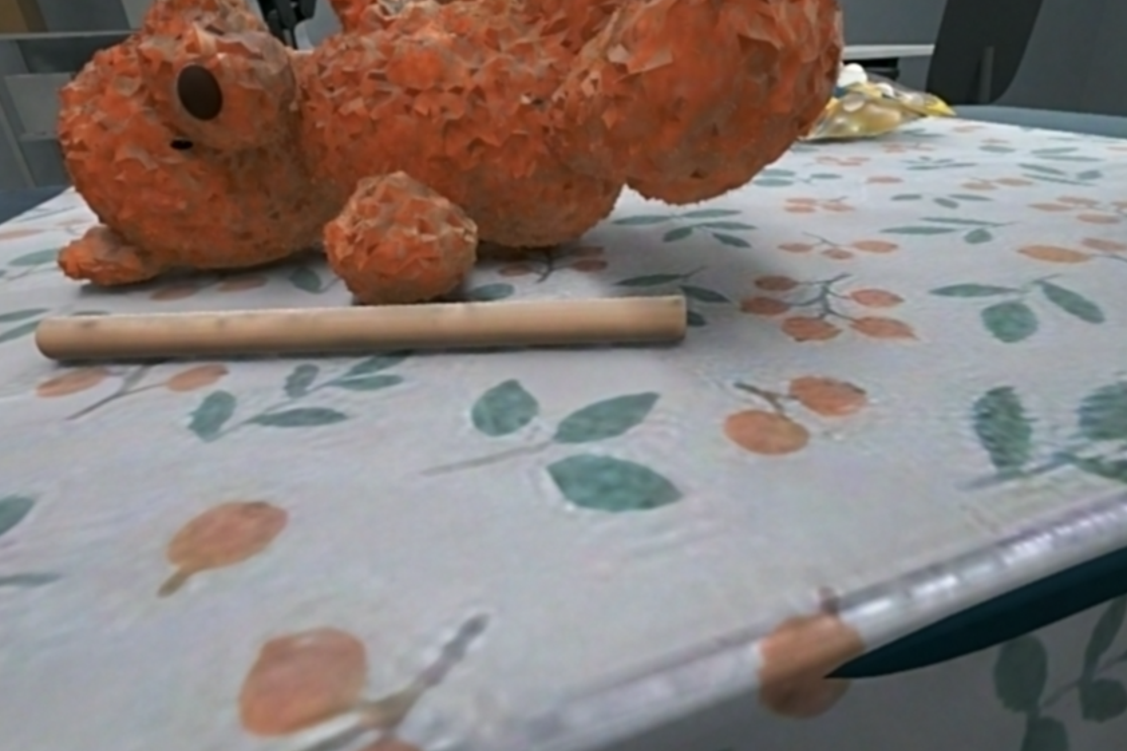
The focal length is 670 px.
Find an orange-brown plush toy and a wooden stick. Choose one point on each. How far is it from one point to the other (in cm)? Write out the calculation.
Orange-brown plush toy: pixel (213, 130), depth ~ 27.9 cm
Wooden stick: pixel (408, 332), depth ~ 23.8 cm
Offset in the image plane ~ 12.8 cm
Depth offset = 27.9 - 23.8 = 4.1 cm
Straight-line distance = sqrt(offset in the image plane**2 + depth offset**2) = sqrt(12.8**2 + 4.1**2) = 13.4 cm
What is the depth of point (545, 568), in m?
0.14
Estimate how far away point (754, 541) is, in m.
0.15
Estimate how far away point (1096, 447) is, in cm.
17.1
